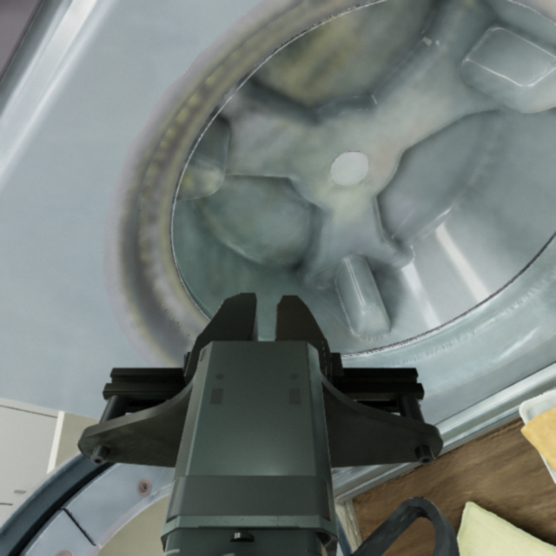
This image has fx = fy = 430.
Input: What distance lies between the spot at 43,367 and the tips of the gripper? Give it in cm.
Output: 12.3 centimetres
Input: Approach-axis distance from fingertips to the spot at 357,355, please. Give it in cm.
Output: 9.4 centimetres
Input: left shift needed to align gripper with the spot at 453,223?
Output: no
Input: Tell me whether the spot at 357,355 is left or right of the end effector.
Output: right
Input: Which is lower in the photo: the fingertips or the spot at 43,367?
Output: the spot at 43,367
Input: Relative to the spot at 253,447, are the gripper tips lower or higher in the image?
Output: higher
